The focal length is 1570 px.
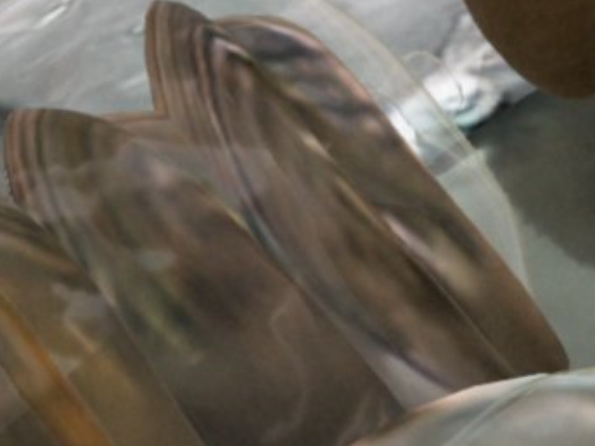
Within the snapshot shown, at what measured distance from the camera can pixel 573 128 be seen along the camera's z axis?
0.32 metres

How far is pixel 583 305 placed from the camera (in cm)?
28.6

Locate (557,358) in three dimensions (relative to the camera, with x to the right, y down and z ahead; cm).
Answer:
(3.7, 1.9, 22.1)

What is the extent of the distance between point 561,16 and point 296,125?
0.09m

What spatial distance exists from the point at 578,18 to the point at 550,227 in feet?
0.16

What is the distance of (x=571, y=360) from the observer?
278 millimetres

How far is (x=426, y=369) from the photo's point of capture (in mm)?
202

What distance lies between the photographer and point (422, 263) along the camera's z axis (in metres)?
0.20

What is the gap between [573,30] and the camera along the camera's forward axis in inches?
10.77

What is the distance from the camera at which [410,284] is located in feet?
0.63

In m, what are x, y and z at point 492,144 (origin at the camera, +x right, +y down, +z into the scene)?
(0.041, -0.016, 0.325)

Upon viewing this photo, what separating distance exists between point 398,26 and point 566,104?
1.86 inches

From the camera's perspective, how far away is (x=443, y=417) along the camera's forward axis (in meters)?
0.16

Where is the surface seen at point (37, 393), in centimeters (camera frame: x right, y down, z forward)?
(-3.0, 2.0, 18.6)

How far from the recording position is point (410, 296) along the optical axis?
0.636 feet
